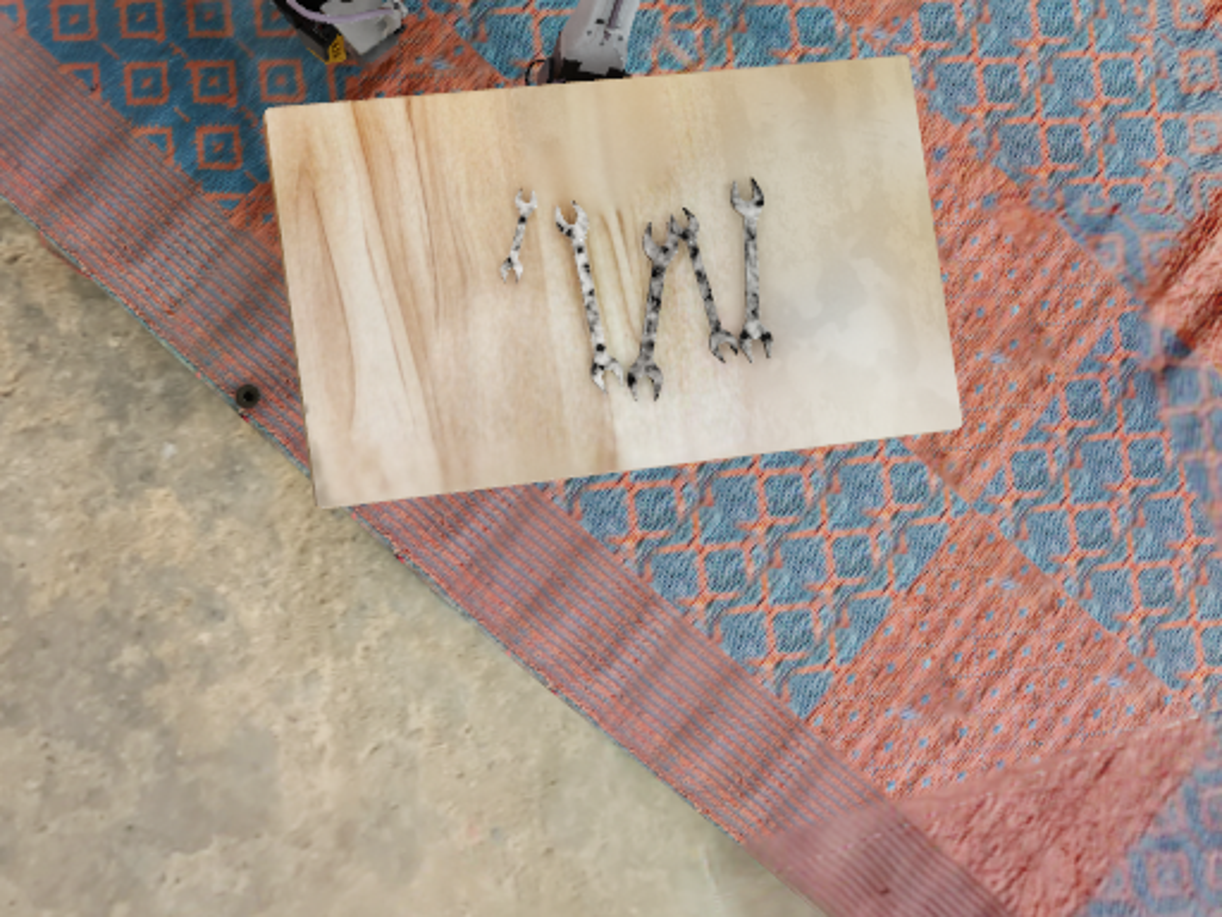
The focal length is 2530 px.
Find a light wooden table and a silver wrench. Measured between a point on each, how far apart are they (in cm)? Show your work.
Light wooden table: at (397, 180), depth ≈ 236.6 cm
Silver wrench: at (753, 285), depth ≈ 244.2 cm
Offset in the image plane ≈ 34.9 cm
Depth offset = 244.2 − 236.6 = 7.6 cm
Straight-line distance = √(offset in the image plane² + depth offset²) = √(34.9² + 7.6²) = 35.7 cm
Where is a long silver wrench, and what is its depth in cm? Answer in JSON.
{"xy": [640, 366], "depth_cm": 240.4}
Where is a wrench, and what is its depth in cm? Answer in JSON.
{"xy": [695, 254], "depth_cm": 243.1}
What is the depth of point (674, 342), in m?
2.42
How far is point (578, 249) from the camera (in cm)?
240.1
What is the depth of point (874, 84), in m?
2.50
